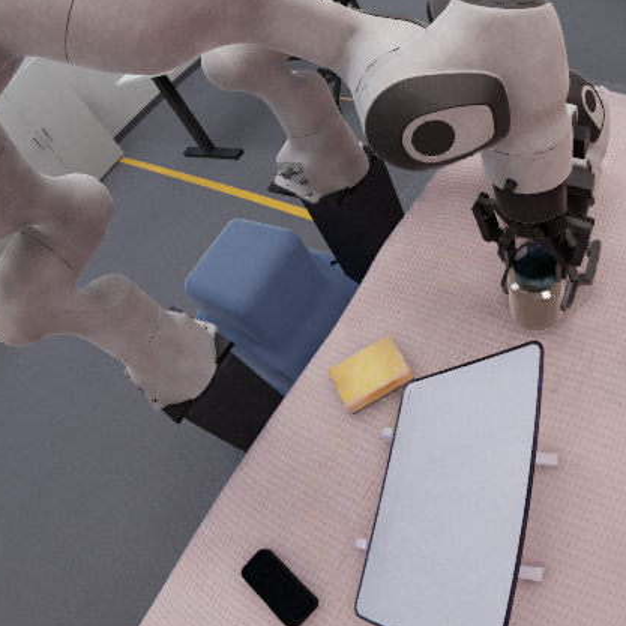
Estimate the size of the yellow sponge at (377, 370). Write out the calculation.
Physical span ≈ 9.9 cm
Edges: (339, 393), (402, 356)
Apparent span = √((402 - 339)² + (393 - 356)²) = 73 px
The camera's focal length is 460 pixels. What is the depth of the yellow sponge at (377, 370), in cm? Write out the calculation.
Distance = focal length × physical span / apparent span = 460 × 9.9 / 73 = 62.4 cm
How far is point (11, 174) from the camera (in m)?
0.35
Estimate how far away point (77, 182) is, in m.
0.49
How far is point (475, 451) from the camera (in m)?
0.41
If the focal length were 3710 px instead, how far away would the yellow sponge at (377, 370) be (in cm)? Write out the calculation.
Distance = focal length × physical span / apparent span = 3710 × 9.9 / 73 = 503.1 cm
